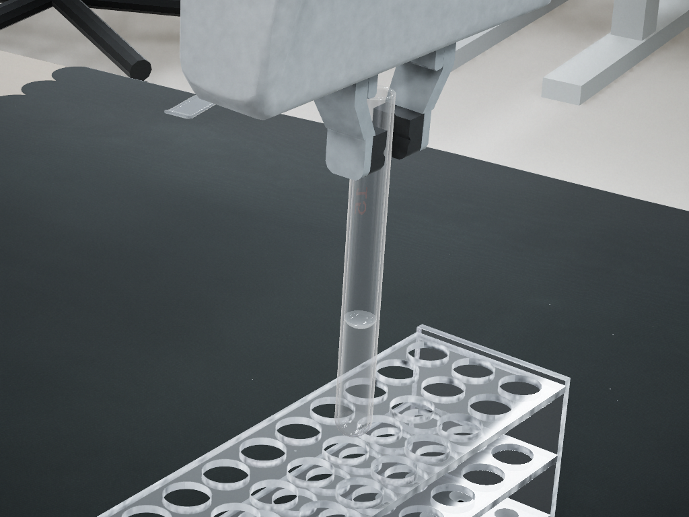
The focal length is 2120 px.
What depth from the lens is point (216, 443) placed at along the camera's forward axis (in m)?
1.023

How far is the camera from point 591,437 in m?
1.048

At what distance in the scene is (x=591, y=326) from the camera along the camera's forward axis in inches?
45.82

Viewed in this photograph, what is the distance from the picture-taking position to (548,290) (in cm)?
120.3

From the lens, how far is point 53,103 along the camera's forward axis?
1.437 m

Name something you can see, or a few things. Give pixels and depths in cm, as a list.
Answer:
- test tube [347,420]: 86.5 cm

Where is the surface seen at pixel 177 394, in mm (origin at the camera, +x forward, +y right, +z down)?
(1066, -84, 68)

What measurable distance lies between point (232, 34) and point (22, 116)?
0.719m

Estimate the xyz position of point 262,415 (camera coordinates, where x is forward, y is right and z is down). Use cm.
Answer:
(105.1, -4.0, 7.8)

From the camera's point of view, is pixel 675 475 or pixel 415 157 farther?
pixel 415 157

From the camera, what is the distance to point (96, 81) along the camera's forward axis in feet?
4.859

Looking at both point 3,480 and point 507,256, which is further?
point 507,256

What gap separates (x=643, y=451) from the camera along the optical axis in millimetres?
1038

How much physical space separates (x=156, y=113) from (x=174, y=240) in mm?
211

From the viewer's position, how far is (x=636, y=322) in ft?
3.841

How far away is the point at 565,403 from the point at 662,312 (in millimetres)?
255

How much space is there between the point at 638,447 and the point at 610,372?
7.9 cm

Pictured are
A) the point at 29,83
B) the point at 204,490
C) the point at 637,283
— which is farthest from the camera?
the point at 29,83
